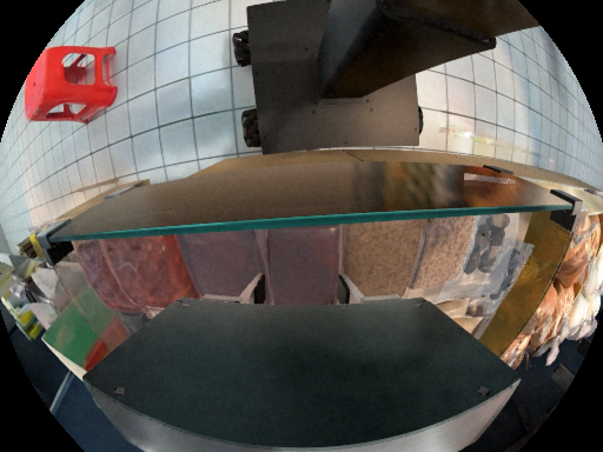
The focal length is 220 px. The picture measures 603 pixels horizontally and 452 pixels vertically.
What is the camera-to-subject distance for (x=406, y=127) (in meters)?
0.621

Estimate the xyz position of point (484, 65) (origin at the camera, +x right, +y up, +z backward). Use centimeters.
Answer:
(103.3, 90.7, -64.7)

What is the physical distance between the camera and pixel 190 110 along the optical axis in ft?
2.665

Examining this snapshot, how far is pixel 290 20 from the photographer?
46.6 centimetres

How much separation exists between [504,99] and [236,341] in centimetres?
162.4

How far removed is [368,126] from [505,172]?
47.6 centimetres

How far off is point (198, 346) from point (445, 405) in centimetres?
8.8

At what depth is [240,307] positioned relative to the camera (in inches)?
4.20

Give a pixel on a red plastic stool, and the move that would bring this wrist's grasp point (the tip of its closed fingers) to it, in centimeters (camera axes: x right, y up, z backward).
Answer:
(94, 95), offset (-105.8, 72.3, -38.6)

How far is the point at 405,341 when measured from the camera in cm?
7.2

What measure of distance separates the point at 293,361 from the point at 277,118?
2.222 ft

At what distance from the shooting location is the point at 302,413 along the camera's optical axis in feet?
0.138

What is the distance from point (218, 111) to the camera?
825 millimetres

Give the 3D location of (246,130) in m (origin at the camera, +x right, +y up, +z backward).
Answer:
(-0.212, 0.371, -0.758)

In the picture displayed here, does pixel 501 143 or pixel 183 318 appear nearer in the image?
pixel 183 318

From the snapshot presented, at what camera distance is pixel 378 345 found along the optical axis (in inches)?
2.85

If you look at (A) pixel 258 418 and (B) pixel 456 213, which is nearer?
(A) pixel 258 418

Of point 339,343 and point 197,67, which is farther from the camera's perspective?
point 197,67
